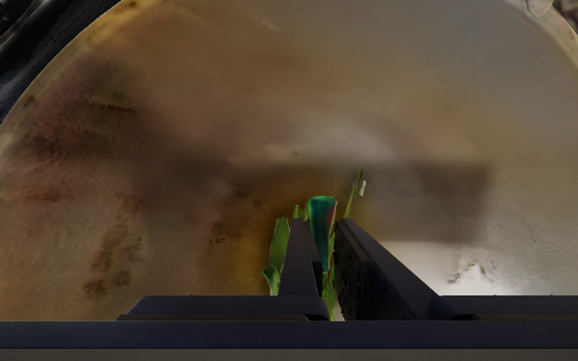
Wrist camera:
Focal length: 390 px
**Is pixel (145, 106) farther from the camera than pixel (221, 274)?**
No.

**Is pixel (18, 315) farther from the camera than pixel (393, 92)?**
No.

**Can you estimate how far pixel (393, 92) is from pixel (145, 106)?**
120 mm.

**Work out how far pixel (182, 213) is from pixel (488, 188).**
167 mm.

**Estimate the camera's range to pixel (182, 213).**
195 mm.

